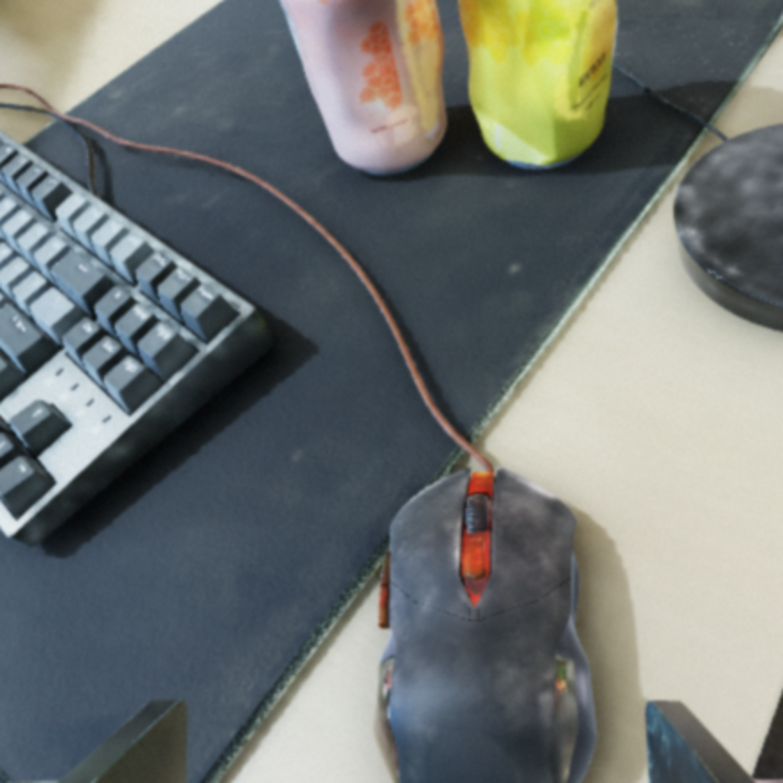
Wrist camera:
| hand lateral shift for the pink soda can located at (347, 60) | left 1.6 inches |
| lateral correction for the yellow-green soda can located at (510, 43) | right |
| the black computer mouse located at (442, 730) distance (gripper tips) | 2.1 inches |
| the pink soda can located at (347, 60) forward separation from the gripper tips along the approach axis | 6.7 inches |
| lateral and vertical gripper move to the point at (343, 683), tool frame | left 1.2 inches; down 0.9 inches |
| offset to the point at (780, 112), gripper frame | right 7.1 inches; up 9.2 inches; forward 8.4 inches |
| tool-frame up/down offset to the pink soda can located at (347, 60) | up 9.4 inches |
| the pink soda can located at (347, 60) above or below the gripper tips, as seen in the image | above |
